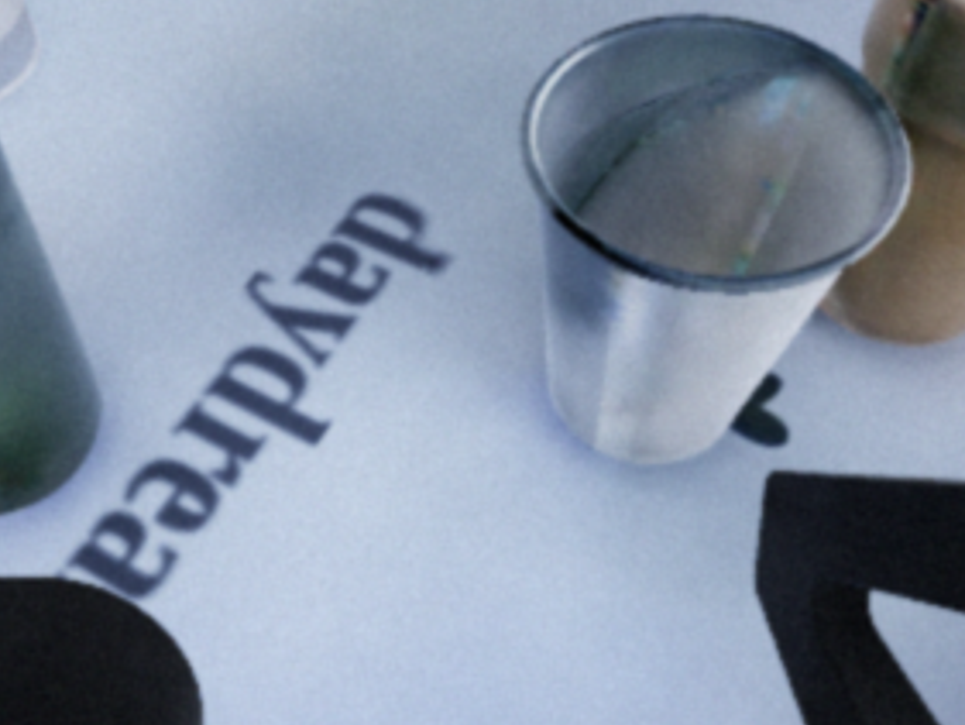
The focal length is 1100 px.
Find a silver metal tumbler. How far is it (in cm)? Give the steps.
Pixel: (733, 128)
Opposite edges: (546, 358), (807, 41)
Span in the image = sqrt((807 - 546)^2 + (358 - 41)^2) = 411 px
Actual span: about 9.8 cm
Depth = focal length * actual span / span in the image = 1100 * 9.8 / 411 = 26.2 cm
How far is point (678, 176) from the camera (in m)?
0.296
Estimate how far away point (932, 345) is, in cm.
32.4
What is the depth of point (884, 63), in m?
0.264
